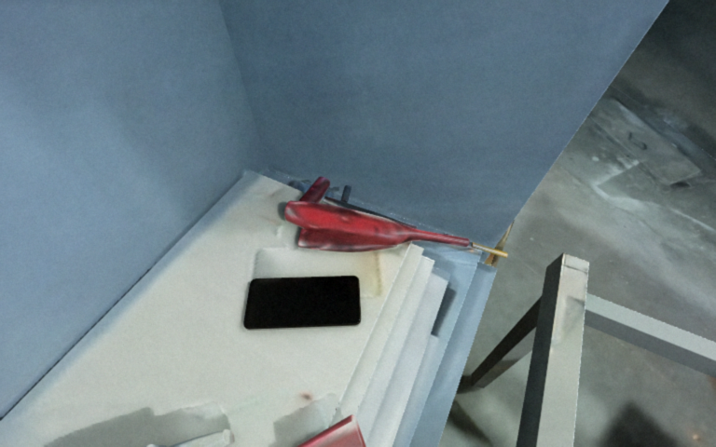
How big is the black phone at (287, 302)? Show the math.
Physical size ≈ 14.7 cm
Endpoints: (246, 304), (360, 301)
Size in pixels = √((360 - 246)² + (304 - 301)²) = 114 px
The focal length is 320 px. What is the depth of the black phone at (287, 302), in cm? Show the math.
Distance from the camera = focal length × physical size / size in pixels = 320 × 14.7 / 114 = 41.3 cm
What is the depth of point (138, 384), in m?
0.36
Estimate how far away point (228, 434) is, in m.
0.31
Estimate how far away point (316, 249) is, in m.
0.46
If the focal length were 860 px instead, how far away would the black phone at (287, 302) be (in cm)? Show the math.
Distance from the camera = focal length × physical size / size in pixels = 860 × 14.7 / 114 = 110.9 cm
